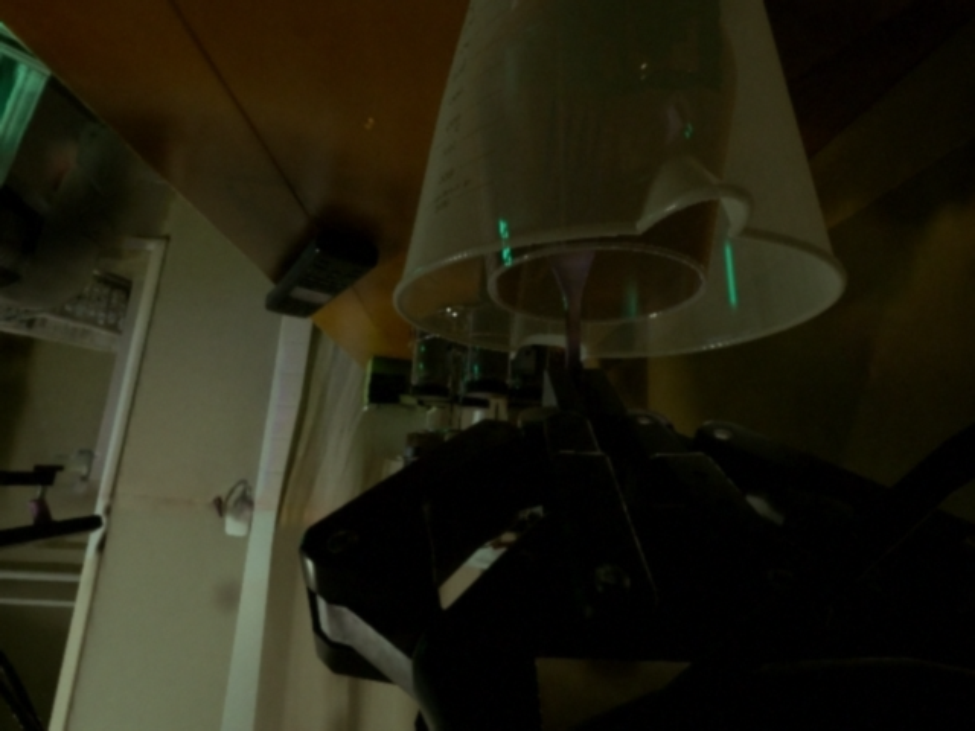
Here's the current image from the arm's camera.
my fingertips and the black remote control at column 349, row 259: how far apart?
1: 54.2 centimetres 2: 13.0 centimetres 3: 26.5 centimetres
Answer:
3
